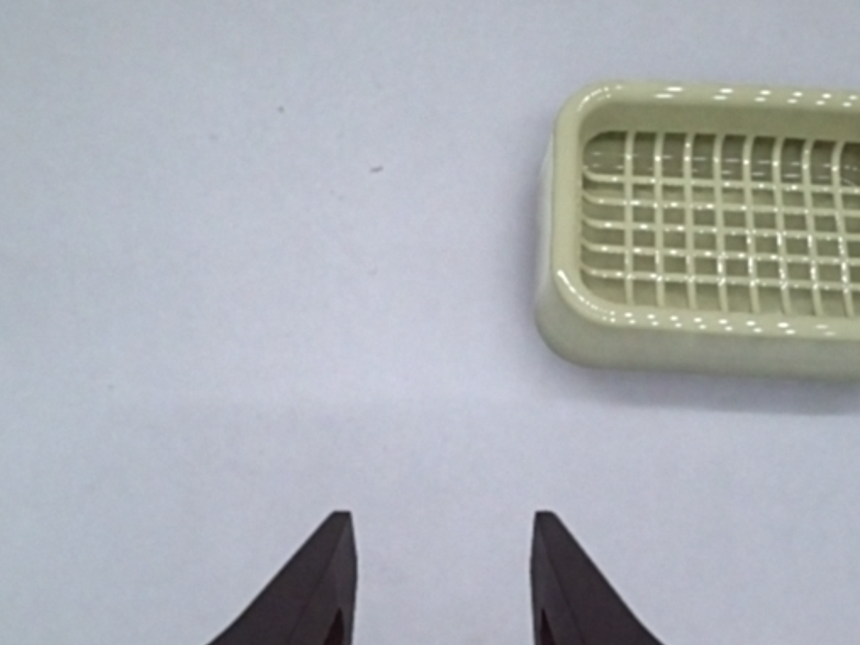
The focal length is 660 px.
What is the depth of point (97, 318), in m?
0.226
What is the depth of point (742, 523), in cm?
20.7
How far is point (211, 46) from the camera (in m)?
0.256
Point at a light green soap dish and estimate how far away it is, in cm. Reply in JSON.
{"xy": [806, 353], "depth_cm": 19.9}
